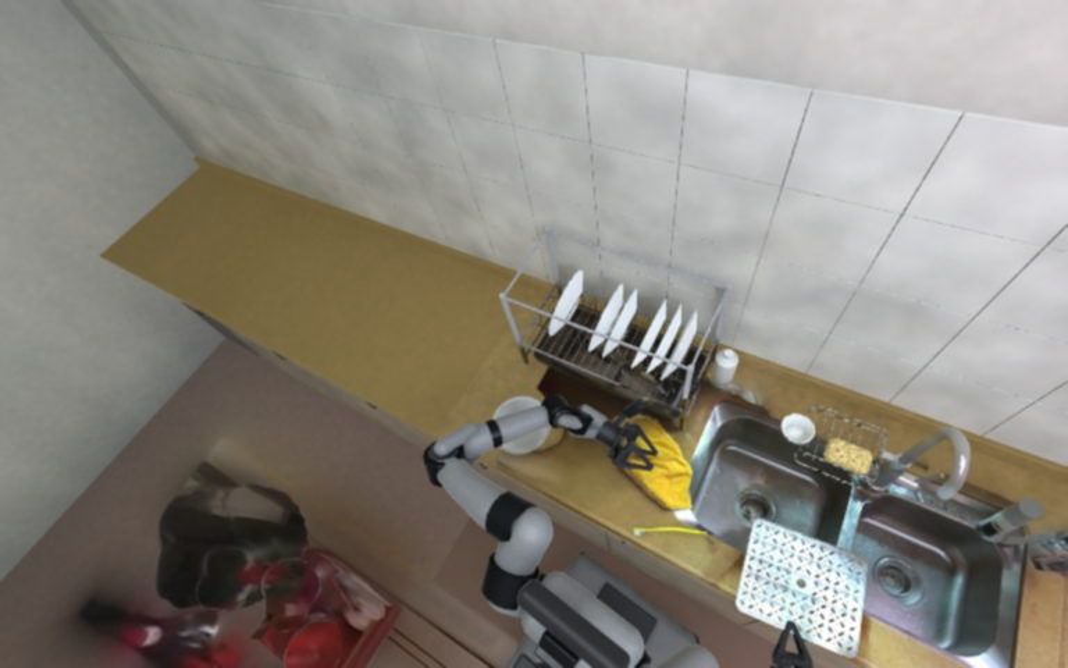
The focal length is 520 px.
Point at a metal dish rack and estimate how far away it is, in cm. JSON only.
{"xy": [684, 404], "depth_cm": 127.6}
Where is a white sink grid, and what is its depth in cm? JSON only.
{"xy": [773, 583], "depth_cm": 115.8}
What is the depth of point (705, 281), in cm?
124.7
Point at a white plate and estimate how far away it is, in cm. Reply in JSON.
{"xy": [565, 305], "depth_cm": 135.9}
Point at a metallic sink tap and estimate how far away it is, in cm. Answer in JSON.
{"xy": [949, 487], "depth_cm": 94.5}
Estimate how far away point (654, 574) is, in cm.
178.8
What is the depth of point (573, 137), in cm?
113.1
